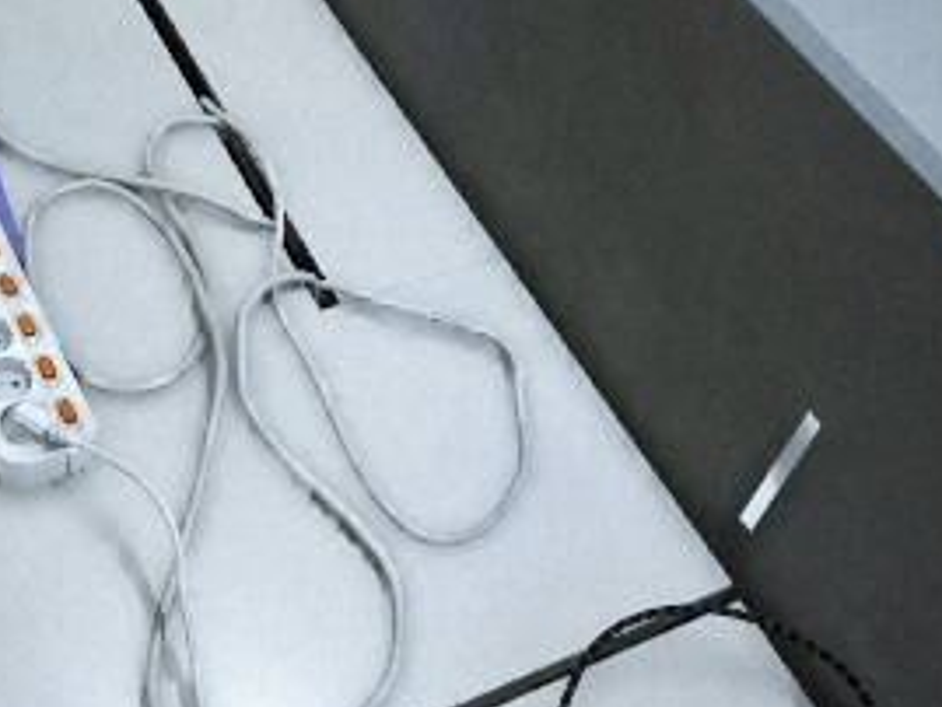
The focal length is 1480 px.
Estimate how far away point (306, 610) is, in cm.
103.0
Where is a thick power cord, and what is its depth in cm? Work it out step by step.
Pixel: (204, 278)
Edge pixels: (91, 384), (216, 322)
Apparent span = sqrt((216 - 91)^2 + (384 - 322)^2) = 140 px
Physical span: about 10.8 cm
Depth = focal length * physical span / apparent span = 1480 * 10.8 / 140 = 114.2 cm
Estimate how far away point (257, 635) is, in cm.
101.3
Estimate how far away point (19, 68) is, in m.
1.364
